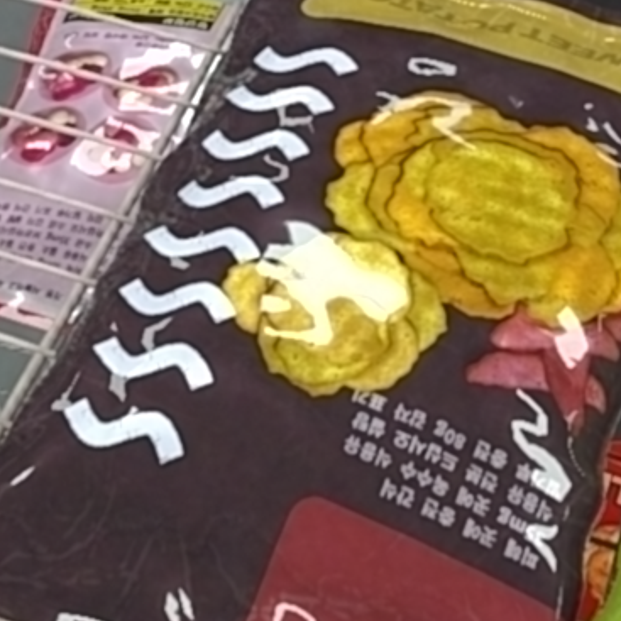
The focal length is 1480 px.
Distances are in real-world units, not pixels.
**distance from the spot at pixel (535, 523) to the spot at pixel (432, 171)?**
3.8 in.

**At what distance from the camera does the spot at pixel (181, 557) appear?**
13.5 in.

**please estimate depth for the spot at pixel (5, 7)**
63.8 in.

**distance camera the spot at pixel (60, 486)**
14.0 in.

**camera to the spot at pixel (359, 364) distance pls**
13.8 in.

